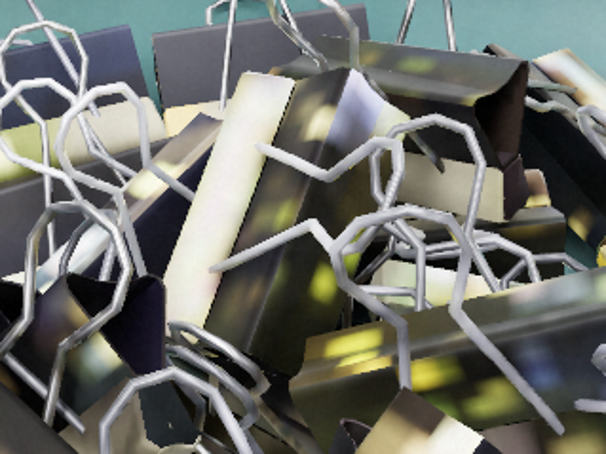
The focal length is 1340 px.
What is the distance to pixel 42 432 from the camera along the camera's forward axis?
0.510 feet

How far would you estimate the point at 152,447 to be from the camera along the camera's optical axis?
15.4 cm

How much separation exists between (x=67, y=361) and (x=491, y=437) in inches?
2.14

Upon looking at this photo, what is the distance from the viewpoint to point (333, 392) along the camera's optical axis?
0.17 metres

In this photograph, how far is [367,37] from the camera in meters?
0.26

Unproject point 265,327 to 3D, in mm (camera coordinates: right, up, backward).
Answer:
(-5, -13, -175)

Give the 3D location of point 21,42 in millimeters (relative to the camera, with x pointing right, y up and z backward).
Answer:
(-59, 39, -281)

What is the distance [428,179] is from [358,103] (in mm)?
42

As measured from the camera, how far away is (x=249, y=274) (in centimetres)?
18.1

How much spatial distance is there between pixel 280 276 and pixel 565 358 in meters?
0.04

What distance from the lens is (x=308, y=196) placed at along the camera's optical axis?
0.18 m

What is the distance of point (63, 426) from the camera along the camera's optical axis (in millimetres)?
166

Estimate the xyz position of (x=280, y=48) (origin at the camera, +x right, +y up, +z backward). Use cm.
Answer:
(-0.4, 3.4, -25.7)

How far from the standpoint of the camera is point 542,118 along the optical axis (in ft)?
0.80

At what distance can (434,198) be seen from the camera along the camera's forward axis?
22.4cm
